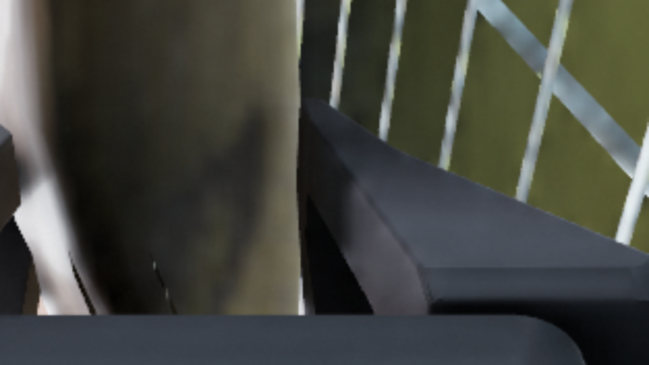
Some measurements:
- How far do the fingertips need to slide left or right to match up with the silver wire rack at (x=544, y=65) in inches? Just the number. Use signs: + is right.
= +2.3
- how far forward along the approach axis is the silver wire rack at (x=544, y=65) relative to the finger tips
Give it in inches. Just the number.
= 1.2
